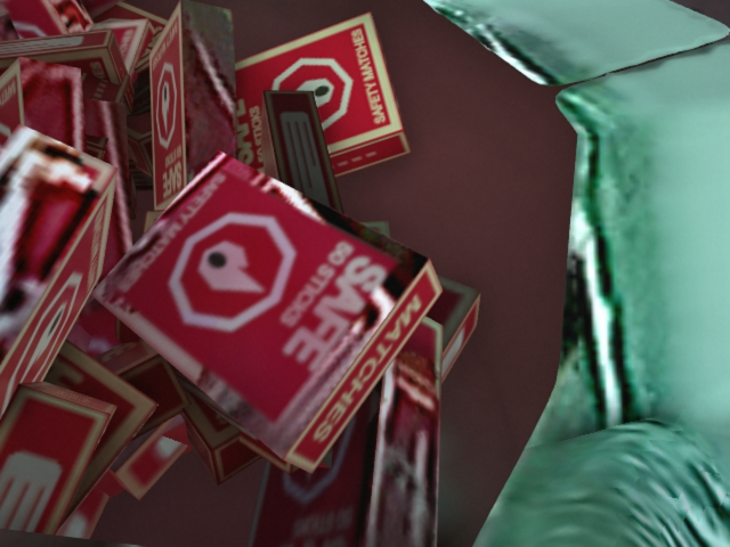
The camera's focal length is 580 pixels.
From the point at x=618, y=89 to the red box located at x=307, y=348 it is 9.9 cm.
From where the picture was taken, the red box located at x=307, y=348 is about 13.8 cm away.
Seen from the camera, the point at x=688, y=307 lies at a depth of 13.3 cm.
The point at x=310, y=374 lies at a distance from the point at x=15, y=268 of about 6.3 cm.
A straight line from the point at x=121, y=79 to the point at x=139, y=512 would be 19.1 cm long.
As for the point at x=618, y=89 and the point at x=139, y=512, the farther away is the point at x=139, y=512.
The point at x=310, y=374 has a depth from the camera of 13.4 cm.
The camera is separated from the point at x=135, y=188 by 28.0 cm.
